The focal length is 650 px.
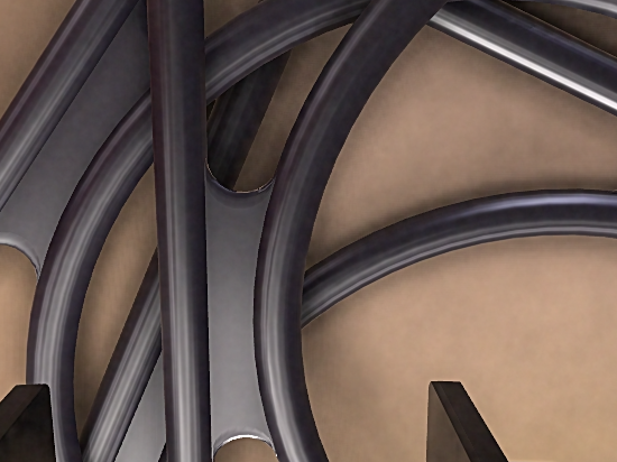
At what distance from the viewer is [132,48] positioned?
17.3cm

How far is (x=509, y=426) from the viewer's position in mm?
218

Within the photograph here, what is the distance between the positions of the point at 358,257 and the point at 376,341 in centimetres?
3.2

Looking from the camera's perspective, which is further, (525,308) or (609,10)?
(525,308)

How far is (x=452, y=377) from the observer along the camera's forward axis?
0.699 feet

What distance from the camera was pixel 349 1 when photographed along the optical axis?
6.66 inches

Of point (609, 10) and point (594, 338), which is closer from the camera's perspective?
point (609, 10)

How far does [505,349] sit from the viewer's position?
211 mm

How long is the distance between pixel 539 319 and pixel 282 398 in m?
0.087

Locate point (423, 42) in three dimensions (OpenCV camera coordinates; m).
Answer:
(0.033, -0.054, 0.188)

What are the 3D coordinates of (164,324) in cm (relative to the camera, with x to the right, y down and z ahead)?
(-4.1, 2.6, 18.2)

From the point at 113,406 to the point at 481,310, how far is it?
0.394 feet

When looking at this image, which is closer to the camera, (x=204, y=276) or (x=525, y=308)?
(x=204, y=276)

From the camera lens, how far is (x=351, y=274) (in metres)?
0.195

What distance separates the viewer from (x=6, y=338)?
20.4 centimetres

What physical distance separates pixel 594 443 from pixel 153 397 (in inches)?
5.83

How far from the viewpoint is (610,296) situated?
208 mm

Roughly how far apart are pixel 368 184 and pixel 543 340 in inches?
3.05

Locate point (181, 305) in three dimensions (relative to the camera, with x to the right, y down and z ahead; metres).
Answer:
(-0.035, 0.021, 0.179)

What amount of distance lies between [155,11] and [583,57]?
4.61 inches

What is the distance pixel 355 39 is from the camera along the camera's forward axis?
165 mm
